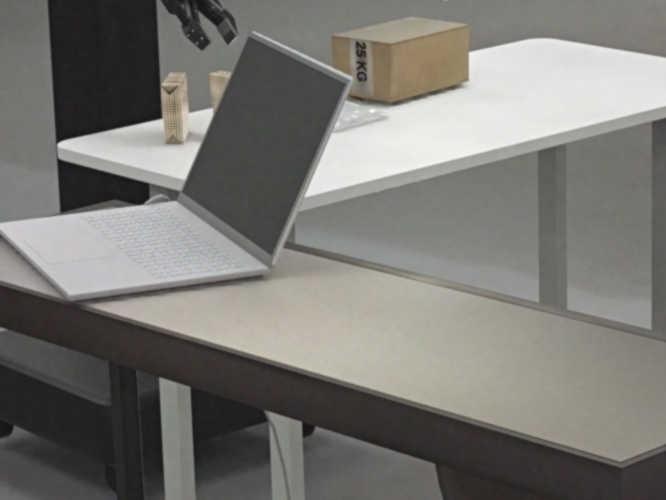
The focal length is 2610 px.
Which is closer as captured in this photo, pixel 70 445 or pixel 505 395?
pixel 505 395

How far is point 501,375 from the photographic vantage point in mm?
2649

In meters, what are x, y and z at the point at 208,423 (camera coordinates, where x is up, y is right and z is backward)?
(-0.333, -0.240, -5.026)

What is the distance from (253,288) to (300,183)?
0.14 metres

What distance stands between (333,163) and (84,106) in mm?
1051

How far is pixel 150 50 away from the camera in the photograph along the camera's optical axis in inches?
201.47

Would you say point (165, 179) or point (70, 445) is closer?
point (165, 179)

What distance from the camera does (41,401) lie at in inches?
198.41

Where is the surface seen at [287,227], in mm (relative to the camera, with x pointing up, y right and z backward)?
(26, -52, -3026)

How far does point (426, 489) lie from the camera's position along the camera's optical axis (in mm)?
4999

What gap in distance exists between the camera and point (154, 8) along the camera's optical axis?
5.11 meters

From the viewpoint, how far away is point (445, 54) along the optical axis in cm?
466.9

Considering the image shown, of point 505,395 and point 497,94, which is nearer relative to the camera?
point 505,395

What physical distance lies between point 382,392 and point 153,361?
355 millimetres

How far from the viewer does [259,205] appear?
3117 millimetres

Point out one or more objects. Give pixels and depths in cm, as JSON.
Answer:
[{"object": "laptop", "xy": [225, 215], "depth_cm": 319.7}, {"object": "brown cardboard box", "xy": [404, 55], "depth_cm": 458.4}, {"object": "beige plaid box", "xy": [175, 109], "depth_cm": 434.0}]

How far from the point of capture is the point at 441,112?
453.1cm

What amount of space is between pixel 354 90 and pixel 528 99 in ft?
1.01
